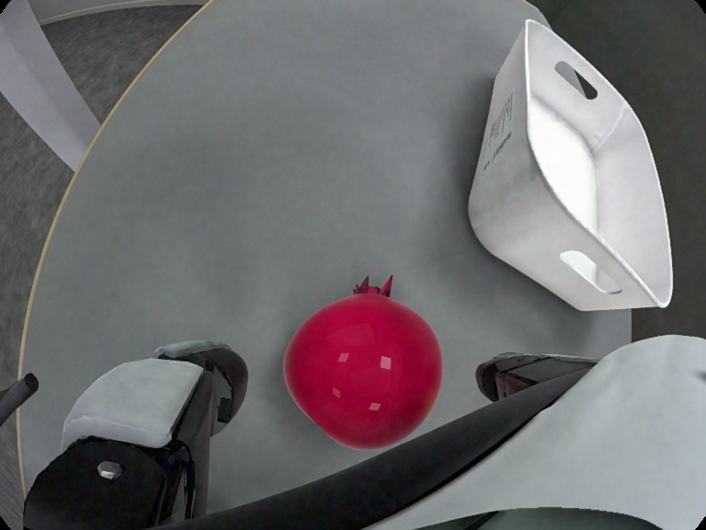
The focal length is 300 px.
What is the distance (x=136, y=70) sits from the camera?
1027 mm

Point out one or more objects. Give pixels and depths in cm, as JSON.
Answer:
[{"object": "white plastic basket", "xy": [558, 222], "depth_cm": 14.0}, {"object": "red pomegranate", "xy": [342, 372], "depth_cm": 10.7}]

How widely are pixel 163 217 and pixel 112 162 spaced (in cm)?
7.8

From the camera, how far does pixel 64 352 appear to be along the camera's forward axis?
13.3 cm

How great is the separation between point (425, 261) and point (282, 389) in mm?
127

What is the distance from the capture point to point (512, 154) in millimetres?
153

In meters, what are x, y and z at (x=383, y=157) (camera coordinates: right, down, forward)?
(0.024, -0.082, 0.219)

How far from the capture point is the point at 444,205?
0.721 feet

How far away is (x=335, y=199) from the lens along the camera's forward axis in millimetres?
201

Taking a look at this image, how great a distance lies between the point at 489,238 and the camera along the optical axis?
0.201m

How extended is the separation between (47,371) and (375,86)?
36.0cm

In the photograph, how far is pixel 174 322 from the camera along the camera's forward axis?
0.160 metres

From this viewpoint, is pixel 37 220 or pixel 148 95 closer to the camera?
pixel 148 95

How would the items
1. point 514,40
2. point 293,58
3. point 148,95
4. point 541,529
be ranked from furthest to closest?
point 514,40, point 293,58, point 148,95, point 541,529

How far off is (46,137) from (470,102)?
74.9cm

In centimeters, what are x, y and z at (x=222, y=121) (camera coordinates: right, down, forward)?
(-10.1, -11.1, 19.9)

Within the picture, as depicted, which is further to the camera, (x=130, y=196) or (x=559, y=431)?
(x=130, y=196)

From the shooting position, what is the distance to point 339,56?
241 millimetres
